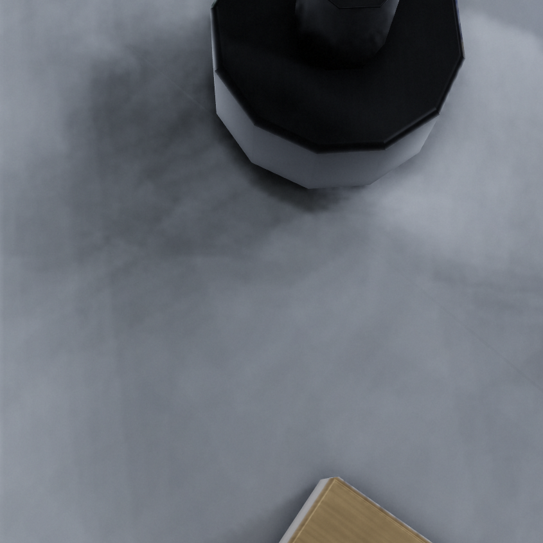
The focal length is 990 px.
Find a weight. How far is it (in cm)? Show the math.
Position in the image: (322, 89)
Opposite edges: (212, 61), (463, 44)
Span in pixels = √((463 − 212)² + (61 − 44)²) = 252 px
True span ≈ 5.8 cm
Distance = focal length × true span / span in pixels = 990 × 5.8 / 252 = 22.8 cm
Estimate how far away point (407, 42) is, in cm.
22.7
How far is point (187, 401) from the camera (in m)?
0.232
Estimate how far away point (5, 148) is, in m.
0.243
